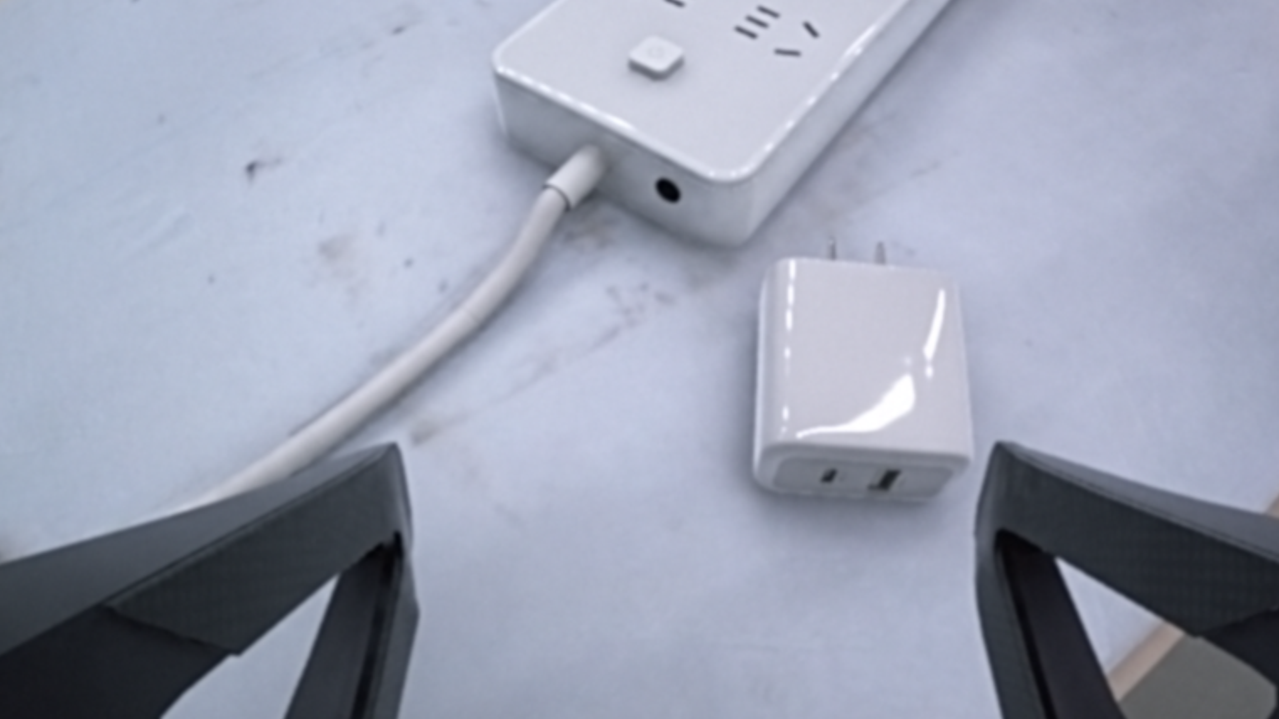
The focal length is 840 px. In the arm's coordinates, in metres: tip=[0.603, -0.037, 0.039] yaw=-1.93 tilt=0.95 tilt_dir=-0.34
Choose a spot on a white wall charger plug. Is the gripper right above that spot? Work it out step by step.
White wall charger plug: at (864, 326)
Going straight down, the gripper lands at: (680, 627)
Error right in the image ≈ 0.041 m
Error up in the image ≈ 0.060 m
Image right, in the arm's axes = (cos(yaw), sin(yaw)) = (cos(-1.93), sin(-1.93)) = (-0.352, -0.936)
Image up, in the arm's axes = (-sin(yaw), cos(yaw)) = (0.936, -0.352)
Move = error right × image right + error up × image up = 0.041 × (-0.352, -0.936) + 0.060 × (0.936, -0.352) = (0.042, -0.059) m
Target = tip + move = (0.603, -0.037) + (0.042, -0.059) = (0.645, -0.096) m
Length of the move = √(0.042² + (-0.059)²) = 0.072 m
Lined up (within 0.02 m)? 0.072 ≥ 0.02, so no
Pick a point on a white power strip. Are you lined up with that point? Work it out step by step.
White power strip: at (666, 54)
Going straight down, the gripper lands at: (680, 627)
Error right in the image ≈ -0.001 m
Error up in the image ≈ 0.144 m
Image right, in the arm's axes = (cos(yaw), sin(yaw)) = (cos(-1.93), sin(-1.93)) = (-0.352, -0.936)
Image up, in the arm's axes = (-sin(yaw), cos(yaw)) = (0.936, -0.352)
Move = error right × image right + error up × image up = -0.001 × (-0.352, -0.936) + 0.144 × (0.936, -0.352) = (0.135, -0.050) m
Target = tip + move = (0.603, -0.037) + (0.135, -0.050) = (0.738, -0.087) m
Length of the move = √(0.135² + (-0.050)²) = 0.144 m
Lined up (within 0.02 m)? 0.144 ≥ 0.02, so no
